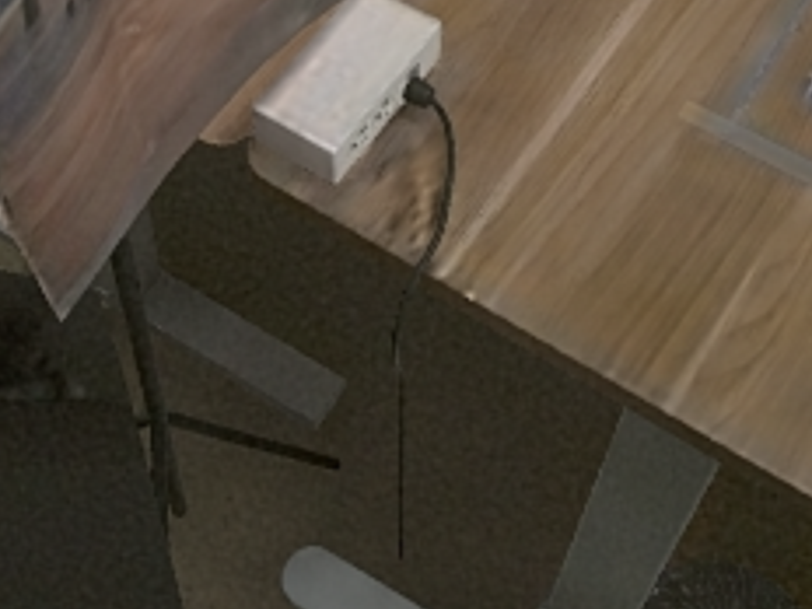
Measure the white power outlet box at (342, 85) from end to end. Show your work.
Physical size ≈ 14.5 cm
Edge pixels: (283, 157), (409, 6)
Size in pixels = sqrt((409 - 283)^2 + (157 - 6)^2) = 197 px
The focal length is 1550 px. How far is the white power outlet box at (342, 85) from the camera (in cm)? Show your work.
Distance from the camera = focal length * physical size / size in pixels = 1550 * 14.5 / 197 = 114.1 cm
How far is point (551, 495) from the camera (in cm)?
185.8
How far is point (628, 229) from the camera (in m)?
1.06
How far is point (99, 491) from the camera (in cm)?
129.0
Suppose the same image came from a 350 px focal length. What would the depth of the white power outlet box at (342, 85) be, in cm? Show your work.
Distance from the camera = focal length * physical size / size in pixels = 350 * 14.5 / 197 = 25.8 cm
